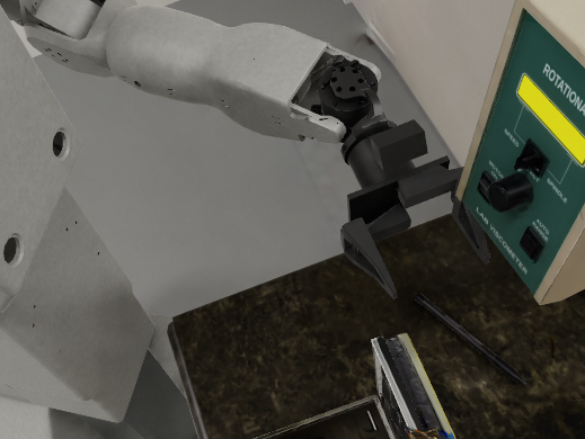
how far away is the surface at 179,262 from the camera in this shot
Measure in mm.
=> 1977
depth of the surface at 445,267
Measure in mm.
=> 858
Checking: how far is the surface at 312,392 from my camera right now? Measure in mm.
=> 801
Does the camera see the surface at 36,169 from a shorter distance than the surface at 213,182? Return a boolean.
=> True
For the surface at 533,271 and the surface at 287,108, whose distance to the camera is larger?
=> surface at 287,108
Estimate the real-world distance between the surface at 312,392 and the surface at 287,108. Measure in mm.
=> 297
